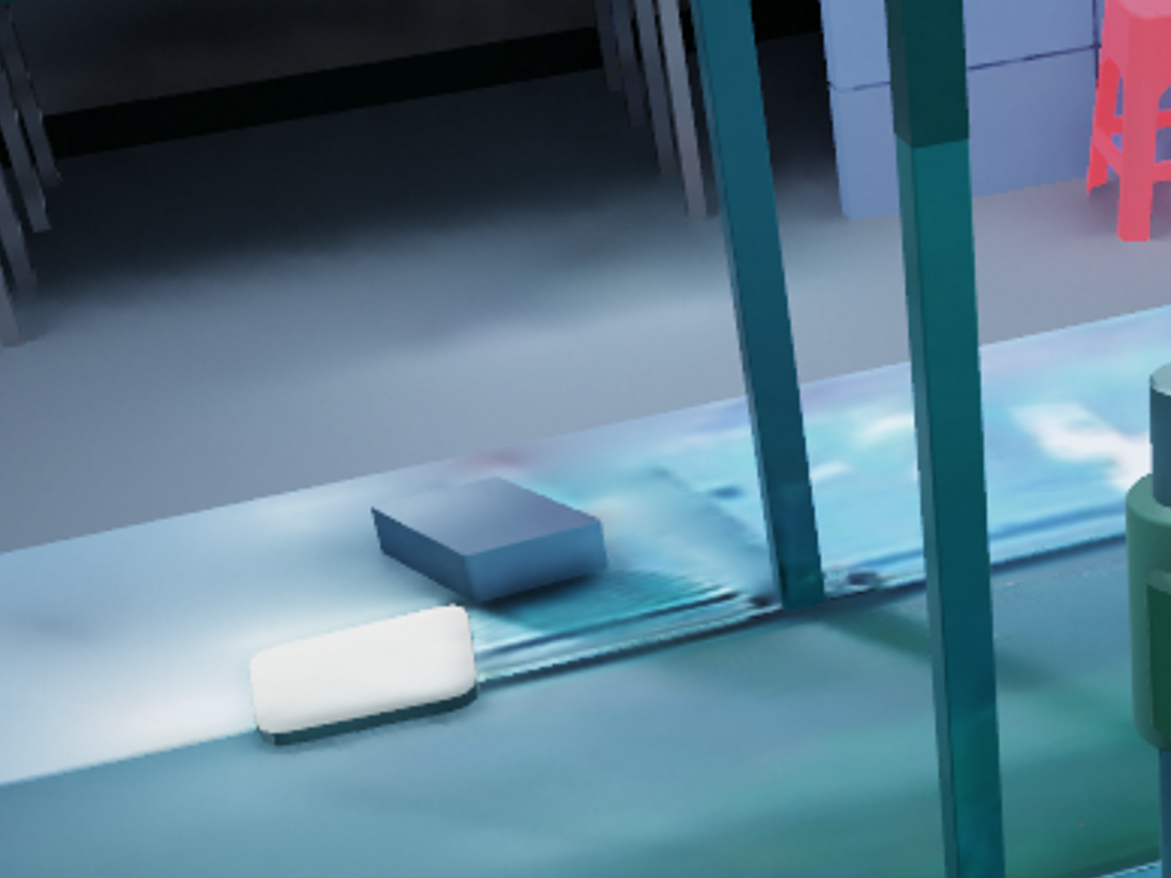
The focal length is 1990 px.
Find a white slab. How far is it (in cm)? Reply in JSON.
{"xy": [297, 689], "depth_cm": 150.3}
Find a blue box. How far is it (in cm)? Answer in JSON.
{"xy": [475, 547], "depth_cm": 160.3}
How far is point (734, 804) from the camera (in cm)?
135.4
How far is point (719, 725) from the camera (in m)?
1.438
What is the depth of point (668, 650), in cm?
153.4
